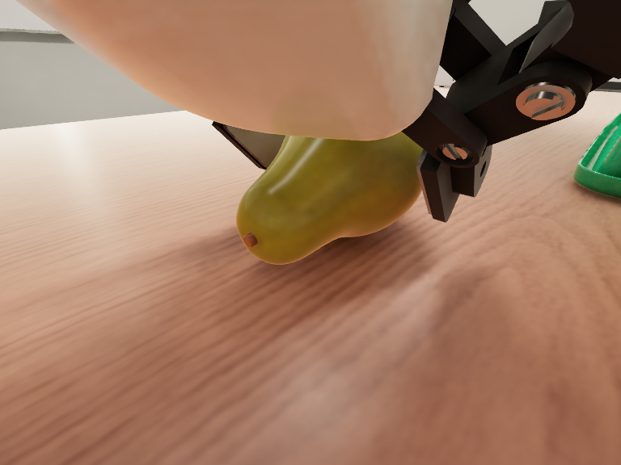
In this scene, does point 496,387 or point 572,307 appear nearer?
point 496,387

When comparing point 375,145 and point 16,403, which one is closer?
point 16,403

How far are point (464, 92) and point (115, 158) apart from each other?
0.885ft

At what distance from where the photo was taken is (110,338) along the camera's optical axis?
9.6 centimetres

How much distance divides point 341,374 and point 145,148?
0.924 feet

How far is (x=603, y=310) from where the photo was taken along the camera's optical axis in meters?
0.11

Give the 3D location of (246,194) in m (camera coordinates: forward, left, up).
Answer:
(0.109, 0.022, 0.013)

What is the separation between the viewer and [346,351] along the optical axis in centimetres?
9.3

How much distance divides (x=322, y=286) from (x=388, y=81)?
3.29 inches

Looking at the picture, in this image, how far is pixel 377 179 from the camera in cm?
11.4

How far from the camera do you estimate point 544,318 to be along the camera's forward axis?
10.6 cm

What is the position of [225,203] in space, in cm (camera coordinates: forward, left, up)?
(18.3, 5.0, 1.7)

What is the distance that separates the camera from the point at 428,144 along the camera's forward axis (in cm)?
7.9

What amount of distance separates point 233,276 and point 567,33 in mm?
113

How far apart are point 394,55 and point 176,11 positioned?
0.109 ft

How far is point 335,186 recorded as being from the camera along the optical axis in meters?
0.11

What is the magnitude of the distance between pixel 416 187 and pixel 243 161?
6.63 inches

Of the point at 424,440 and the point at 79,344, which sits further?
the point at 79,344

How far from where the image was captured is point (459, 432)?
0.241 feet

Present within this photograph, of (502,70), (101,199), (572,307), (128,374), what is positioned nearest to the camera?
(502,70)

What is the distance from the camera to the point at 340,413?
0.252 ft

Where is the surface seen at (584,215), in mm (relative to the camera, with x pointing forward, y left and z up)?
(177, -154, 9)

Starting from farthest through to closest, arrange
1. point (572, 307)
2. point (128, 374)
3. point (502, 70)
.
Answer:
1. point (572, 307)
2. point (128, 374)
3. point (502, 70)
